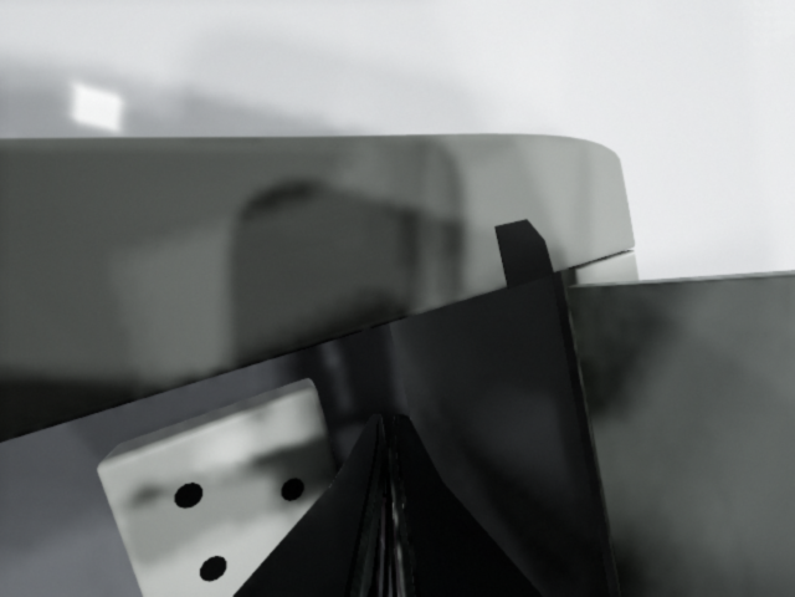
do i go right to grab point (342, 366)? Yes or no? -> No.
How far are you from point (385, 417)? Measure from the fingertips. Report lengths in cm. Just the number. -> 1.3
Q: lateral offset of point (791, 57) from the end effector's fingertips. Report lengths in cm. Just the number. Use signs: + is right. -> 8.9
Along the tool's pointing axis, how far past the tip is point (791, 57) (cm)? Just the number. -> 0.7
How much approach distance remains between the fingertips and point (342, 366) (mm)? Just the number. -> 15
